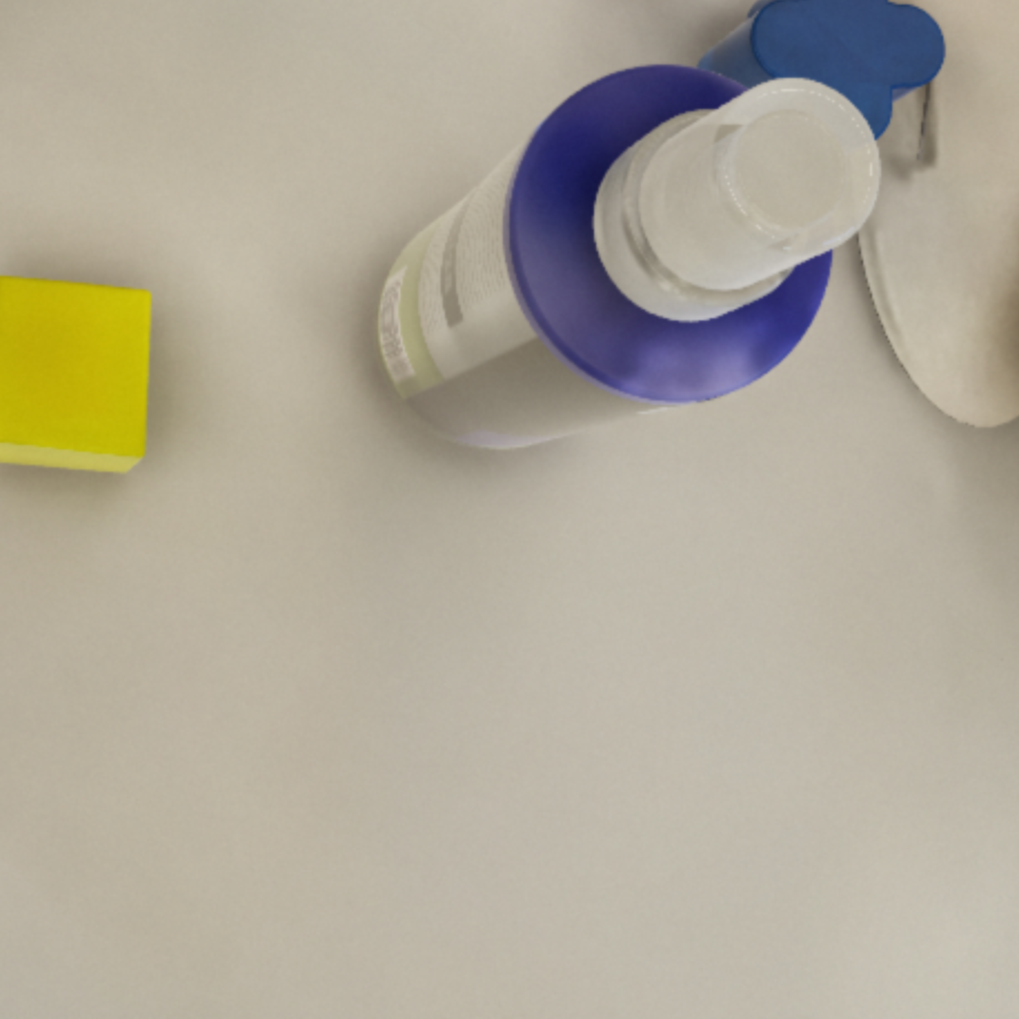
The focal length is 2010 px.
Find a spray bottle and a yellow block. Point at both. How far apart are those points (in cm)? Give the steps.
Spray bottle: at (497, 317), depth ≈ 31.3 cm
Yellow block: at (65, 341), depth ≈ 37.6 cm
Offset across the image ≈ 8.5 cm
Depth offset = 37.6 − 31.3 = 6.3 cm
Straight-line distance = √(offset across the image² + depth offset²) = √(8.5² + 6.3²) = 10.6 cm
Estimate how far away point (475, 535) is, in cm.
42.8
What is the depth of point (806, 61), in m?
0.410
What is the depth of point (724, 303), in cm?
27.8
